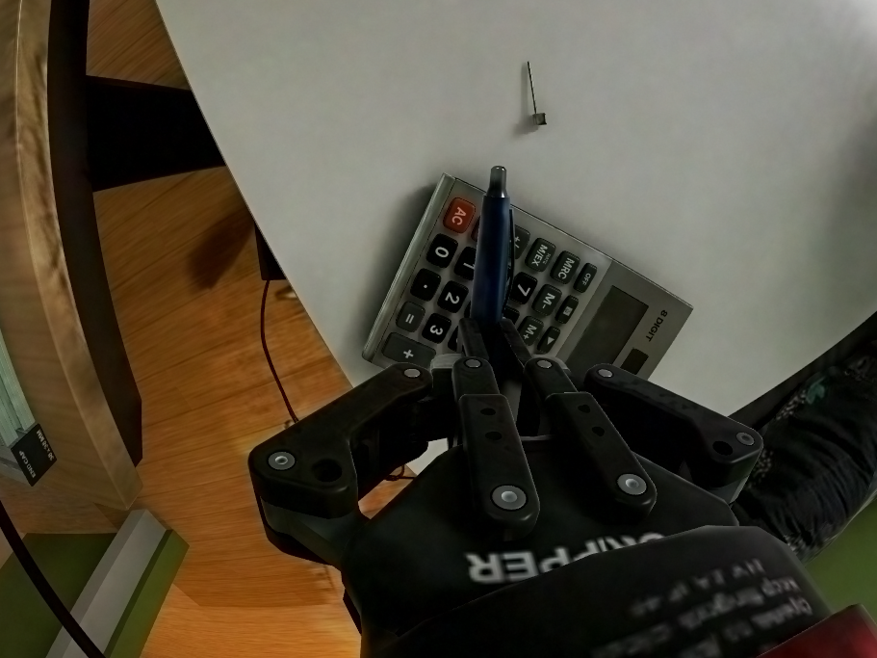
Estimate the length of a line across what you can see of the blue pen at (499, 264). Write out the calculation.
True size ≈ 1.5 cm
Opposite edges: (474, 262), (514, 266)
Size in the image = √((514 − 474)² + (266 − 262)²) = 40 px
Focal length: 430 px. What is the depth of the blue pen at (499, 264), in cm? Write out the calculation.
Depth = focal length × true size ÷ size in the image = 430 × 1.5 ÷ 40 = 16.1 cm
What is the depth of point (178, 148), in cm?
41.0
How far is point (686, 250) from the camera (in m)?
0.206
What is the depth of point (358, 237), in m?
0.205
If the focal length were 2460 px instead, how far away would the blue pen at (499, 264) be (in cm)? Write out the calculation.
Depth = focal length × true size ÷ size in the image = 2460 × 1.5 ÷ 40 = 92.2 cm
